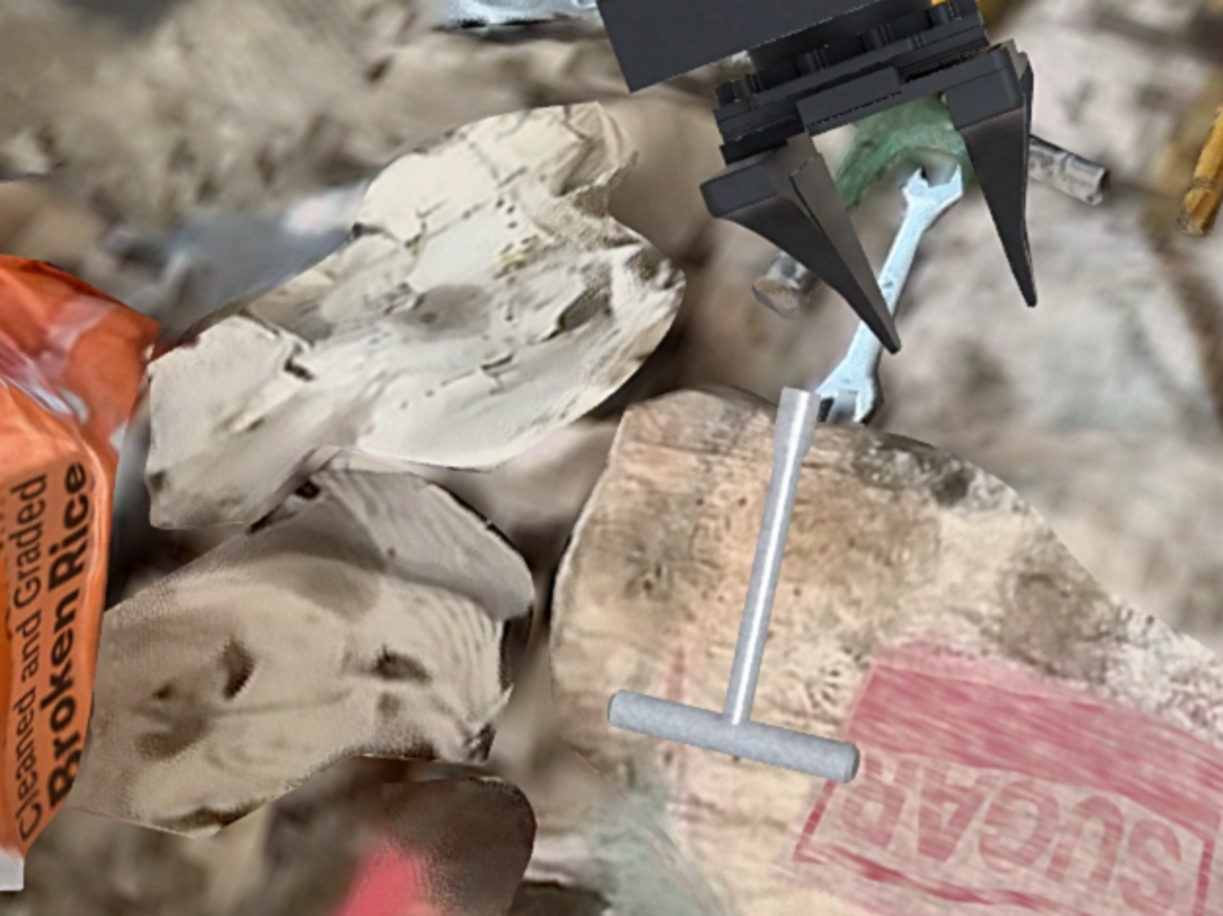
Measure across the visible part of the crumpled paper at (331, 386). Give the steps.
Physical size: about 24.3 cm
Edges: (150, 501), (607, 213)
Size in the image = sqrt((607 - 150)^2 + (501 - 213)^2) = 540 px
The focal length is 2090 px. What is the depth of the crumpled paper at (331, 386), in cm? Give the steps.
Distance from the camera = focal length * physical size / size in the image = 2090 * 24.3 / 540 = 94.0 cm
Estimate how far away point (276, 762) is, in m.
0.88
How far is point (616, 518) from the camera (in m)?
0.83
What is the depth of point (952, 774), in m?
0.79
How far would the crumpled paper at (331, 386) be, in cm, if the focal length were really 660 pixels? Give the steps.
Distance from the camera = focal length * physical size / size in the image = 660 * 24.3 / 540 = 29.7 cm
